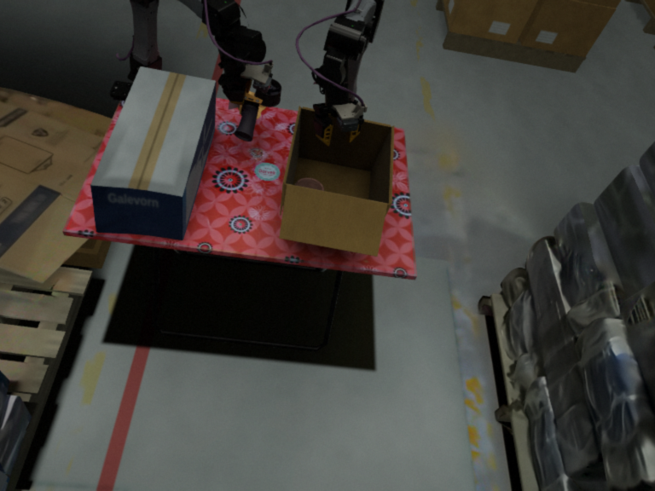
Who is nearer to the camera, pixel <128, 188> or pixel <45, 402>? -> pixel <128, 188>
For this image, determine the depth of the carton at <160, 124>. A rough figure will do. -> Depth: 4 feet.
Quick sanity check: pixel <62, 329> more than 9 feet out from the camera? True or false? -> false
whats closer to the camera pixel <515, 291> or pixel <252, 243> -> Pixel <252, 243> is nearer.
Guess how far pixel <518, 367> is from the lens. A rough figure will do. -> The depth is 6 feet.
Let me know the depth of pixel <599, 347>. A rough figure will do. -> 5 feet or so.
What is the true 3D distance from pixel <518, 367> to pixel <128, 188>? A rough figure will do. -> My estimate is 5 feet.
